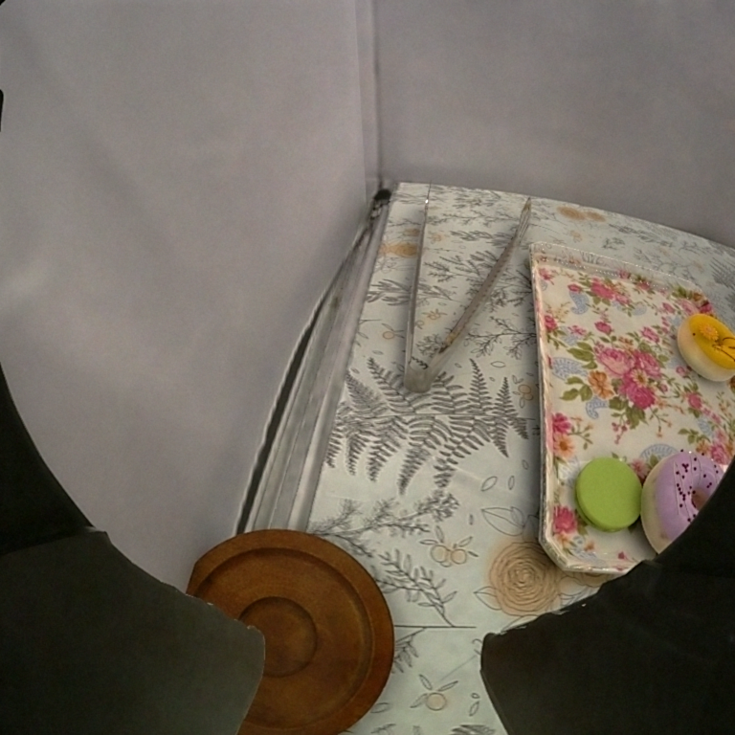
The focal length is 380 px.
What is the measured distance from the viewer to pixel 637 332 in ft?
0.880

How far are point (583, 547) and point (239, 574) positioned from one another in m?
0.178

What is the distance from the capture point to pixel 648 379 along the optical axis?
0.770 ft

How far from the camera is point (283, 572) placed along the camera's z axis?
0.163 meters

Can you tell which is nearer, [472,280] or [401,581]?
[401,581]

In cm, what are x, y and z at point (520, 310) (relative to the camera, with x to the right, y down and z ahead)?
(12.7, -4.7, 29.7)

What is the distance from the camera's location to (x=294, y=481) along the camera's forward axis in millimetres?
255

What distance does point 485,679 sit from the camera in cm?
6.9

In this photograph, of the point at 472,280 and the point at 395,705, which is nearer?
the point at 395,705

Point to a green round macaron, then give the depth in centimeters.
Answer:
(599, 486), 17.9 centimeters

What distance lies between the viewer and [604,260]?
12.88 inches

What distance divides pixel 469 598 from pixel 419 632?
0.029m

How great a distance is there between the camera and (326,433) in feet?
0.774

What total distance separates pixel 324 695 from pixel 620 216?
611 millimetres

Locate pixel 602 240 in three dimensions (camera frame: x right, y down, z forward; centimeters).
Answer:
(28.4, -15.3, 38.2)

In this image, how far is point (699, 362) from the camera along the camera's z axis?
227mm

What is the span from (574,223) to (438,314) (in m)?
0.273

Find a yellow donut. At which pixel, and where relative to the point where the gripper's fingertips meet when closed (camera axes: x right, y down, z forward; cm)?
(714,357), offset (27.6, -7.4, 13.7)

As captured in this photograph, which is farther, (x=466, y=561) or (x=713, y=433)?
(x=713, y=433)
